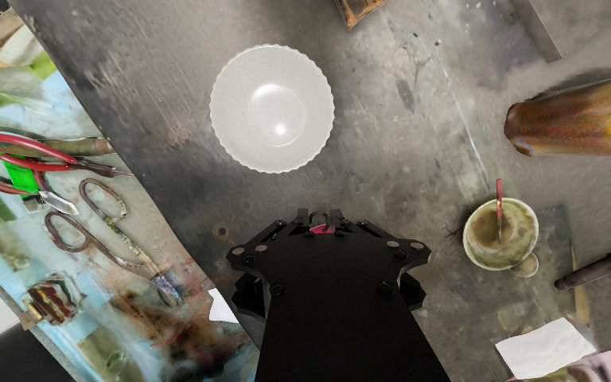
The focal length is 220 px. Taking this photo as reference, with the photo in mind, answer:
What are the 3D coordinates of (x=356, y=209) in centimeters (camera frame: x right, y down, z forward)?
(4.9, 1.8, 21.7)

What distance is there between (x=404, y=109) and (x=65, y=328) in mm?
452

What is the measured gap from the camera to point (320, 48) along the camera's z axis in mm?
193

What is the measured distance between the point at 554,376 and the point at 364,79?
38.3 centimetres

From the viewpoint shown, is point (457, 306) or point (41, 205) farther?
point (41, 205)

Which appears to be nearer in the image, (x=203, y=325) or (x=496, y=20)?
(x=496, y=20)

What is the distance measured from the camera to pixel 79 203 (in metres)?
0.294

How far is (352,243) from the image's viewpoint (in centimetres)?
10.6

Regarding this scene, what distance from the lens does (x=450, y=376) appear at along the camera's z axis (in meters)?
0.252

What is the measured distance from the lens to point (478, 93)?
205 millimetres

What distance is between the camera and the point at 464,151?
0.699 feet

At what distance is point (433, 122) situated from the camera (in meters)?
0.207

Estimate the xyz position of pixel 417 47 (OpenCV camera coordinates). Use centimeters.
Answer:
(9.8, -12.6, 19.6)

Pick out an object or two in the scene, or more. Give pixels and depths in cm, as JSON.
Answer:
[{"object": "dark brown tool handle", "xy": [605, 265], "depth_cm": 22.8}, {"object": "scissors", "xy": [161, 282], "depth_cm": 31.2}, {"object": "white rectangular sheet", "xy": [544, 342], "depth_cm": 24.3}, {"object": "brown cylinder", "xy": [554, 132], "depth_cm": 17.4}, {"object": "red handled pliers", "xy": [81, 164], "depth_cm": 27.0}, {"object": "translucent glass dish", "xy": [262, 116], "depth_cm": 19.4}]

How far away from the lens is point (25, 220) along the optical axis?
0.286 metres

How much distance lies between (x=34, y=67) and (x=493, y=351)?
0.592 metres

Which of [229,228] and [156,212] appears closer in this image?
[229,228]

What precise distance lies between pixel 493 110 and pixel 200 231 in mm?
297
